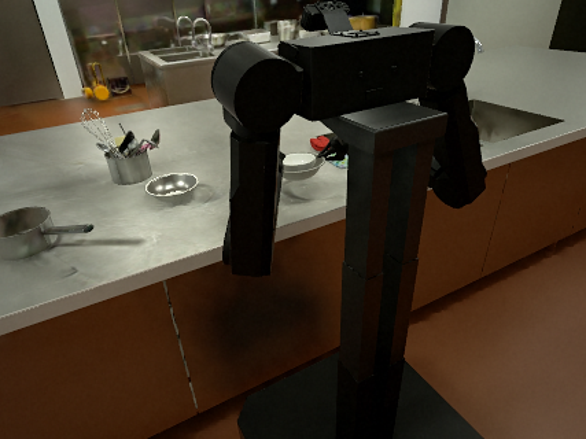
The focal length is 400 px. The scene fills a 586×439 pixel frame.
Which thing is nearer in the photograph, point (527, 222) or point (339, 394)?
point (339, 394)

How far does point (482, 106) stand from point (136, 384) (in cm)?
213.6

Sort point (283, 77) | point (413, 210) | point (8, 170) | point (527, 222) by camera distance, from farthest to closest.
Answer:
point (527, 222), point (8, 170), point (413, 210), point (283, 77)

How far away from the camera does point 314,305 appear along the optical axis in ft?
4.759

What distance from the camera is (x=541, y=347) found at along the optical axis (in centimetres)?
176.1

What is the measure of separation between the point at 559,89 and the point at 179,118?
2.157 meters

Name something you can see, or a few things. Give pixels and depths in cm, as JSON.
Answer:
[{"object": "steel utensil holder", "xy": [128, 168], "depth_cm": 142.3}, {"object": "steel saucepan", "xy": [7, 246], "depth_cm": 103.6}]

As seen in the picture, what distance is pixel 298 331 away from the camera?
1.469 metres

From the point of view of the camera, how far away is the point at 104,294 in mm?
980

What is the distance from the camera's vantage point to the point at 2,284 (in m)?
0.975

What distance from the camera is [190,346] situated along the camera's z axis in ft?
4.060

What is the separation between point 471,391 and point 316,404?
2.296 feet

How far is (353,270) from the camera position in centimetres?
81.0

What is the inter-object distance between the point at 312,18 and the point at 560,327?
6.036 ft

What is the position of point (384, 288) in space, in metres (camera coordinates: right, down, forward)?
(0.205, 0.155, 0.899)

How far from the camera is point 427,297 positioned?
5.949 ft

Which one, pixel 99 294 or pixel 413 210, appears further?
pixel 99 294

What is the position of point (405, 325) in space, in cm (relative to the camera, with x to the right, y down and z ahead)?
(26.0, 24.6, 93.1)
